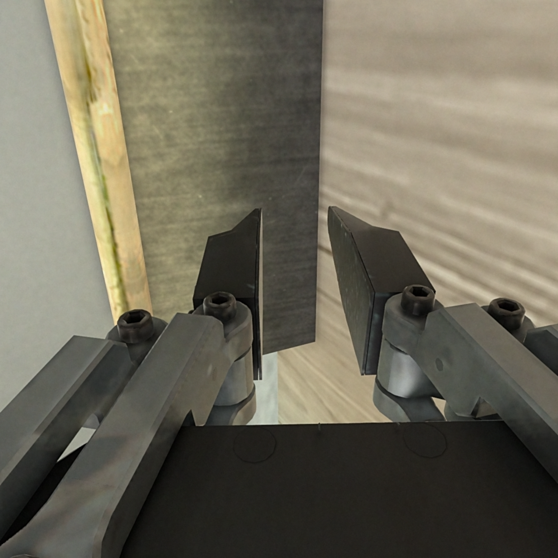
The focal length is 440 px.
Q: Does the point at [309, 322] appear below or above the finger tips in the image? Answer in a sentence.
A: The point at [309, 322] appears below the finger tips in the image.
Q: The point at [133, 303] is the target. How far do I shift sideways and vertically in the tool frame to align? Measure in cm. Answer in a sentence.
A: You'd move 6.6 centimetres left and 5.2 centimetres down.
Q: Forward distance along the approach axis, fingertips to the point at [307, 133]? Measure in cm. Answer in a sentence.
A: The point at [307, 133] is 5.6 centimetres ahead.
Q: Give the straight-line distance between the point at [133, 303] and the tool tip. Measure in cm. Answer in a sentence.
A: I'd put it at 8.9 centimetres.
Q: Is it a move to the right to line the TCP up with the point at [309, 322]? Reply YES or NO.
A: YES
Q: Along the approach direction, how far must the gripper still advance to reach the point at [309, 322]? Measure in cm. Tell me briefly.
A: The point at [309, 322]: 5.5 centimetres.
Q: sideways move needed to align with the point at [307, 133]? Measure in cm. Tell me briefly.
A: About 0.8 centimetres right.
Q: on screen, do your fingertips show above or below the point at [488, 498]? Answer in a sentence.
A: In the image, the fingertips are above the point at [488, 498].
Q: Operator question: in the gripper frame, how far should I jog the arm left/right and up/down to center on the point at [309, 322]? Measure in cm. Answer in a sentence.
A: You'd move 1.2 centimetres right and 8.3 centimetres down.
